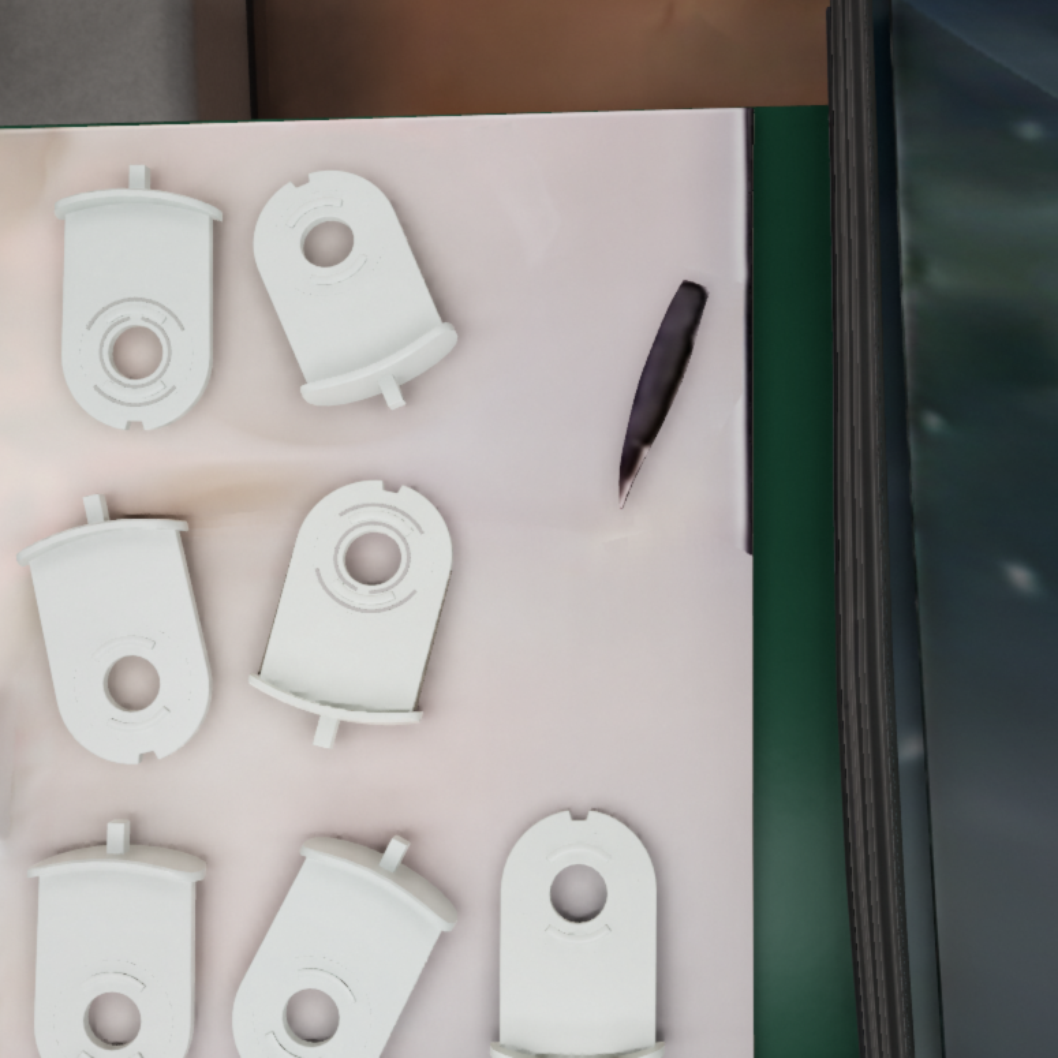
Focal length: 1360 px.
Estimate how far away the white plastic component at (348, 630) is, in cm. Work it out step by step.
Actual size ≈ 9.7 cm
Endpoints: (324, 747), (379, 480)
Size in pixels = sqrt((379 - 324)^2 + (747 - 480)^2) = 273 px
Depth = focal length * actual size / size in pixels = 1360 * 9.7 / 273 = 48.3 cm
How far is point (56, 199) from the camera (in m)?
0.511
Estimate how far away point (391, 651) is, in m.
0.480
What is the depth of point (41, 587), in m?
0.483
